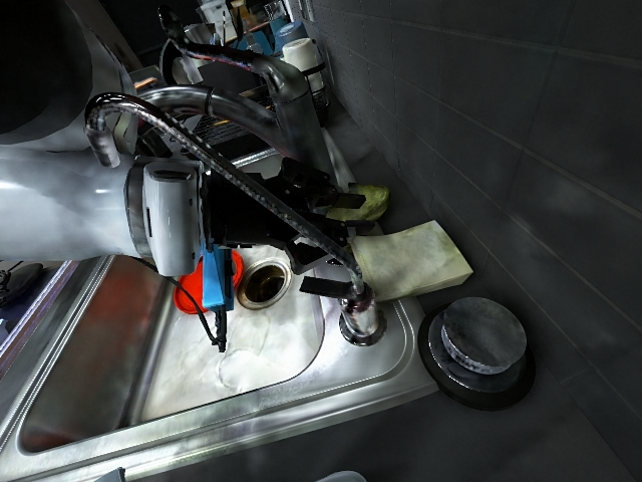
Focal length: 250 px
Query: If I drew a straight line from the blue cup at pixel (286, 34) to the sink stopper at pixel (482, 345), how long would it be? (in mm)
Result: Approx. 707 millimetres.
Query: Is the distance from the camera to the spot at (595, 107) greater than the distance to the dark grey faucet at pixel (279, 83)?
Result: No.
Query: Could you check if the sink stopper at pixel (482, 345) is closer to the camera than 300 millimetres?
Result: Yes.
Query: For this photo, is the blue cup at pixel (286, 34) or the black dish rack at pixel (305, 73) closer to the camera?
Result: The black dish rack.
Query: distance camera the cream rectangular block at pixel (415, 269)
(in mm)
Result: Approx. 242 millimetres.
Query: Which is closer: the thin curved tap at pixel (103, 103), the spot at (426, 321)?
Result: The thin curved tap at pixel (103, 103).
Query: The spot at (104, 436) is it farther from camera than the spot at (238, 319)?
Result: No.
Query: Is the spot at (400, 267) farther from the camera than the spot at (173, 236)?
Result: Yes.
